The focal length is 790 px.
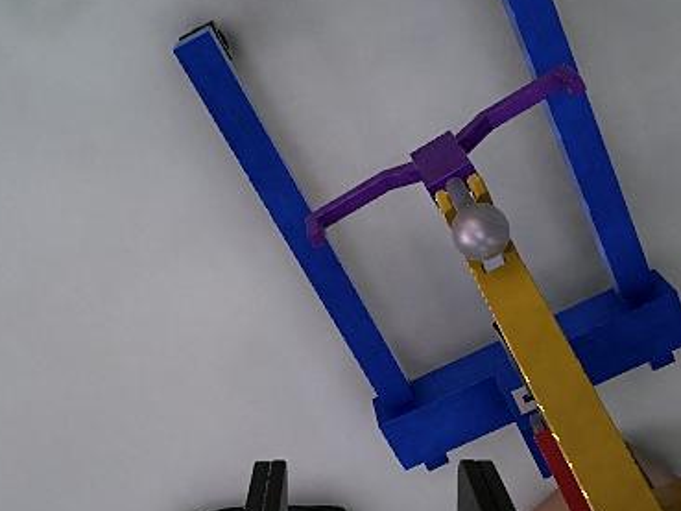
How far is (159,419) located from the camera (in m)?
0.423

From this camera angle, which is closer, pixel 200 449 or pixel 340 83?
pixel 340 83

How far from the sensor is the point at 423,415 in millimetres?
384

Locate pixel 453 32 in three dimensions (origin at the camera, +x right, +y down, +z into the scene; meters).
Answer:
(0.049, -0.098, 0.345)

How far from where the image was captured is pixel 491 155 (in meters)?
0.374

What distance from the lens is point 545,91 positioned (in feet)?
0.757

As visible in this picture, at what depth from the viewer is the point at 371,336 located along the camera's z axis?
370mm

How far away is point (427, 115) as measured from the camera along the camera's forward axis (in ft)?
1.186

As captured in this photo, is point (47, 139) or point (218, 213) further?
point (218, 213)

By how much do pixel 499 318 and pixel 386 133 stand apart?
190 millimetres

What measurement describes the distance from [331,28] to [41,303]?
19.1 cm

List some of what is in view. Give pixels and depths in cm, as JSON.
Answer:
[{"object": "spreader", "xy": [445, 166], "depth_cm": 21.8}]

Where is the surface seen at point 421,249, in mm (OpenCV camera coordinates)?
(40, -3, 393)

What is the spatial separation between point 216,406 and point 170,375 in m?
0.031

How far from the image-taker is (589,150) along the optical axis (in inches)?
13.33

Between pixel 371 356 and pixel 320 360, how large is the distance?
0.162 feet

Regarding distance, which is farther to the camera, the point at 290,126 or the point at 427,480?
the point at 427,480

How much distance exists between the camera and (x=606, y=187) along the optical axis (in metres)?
0.348
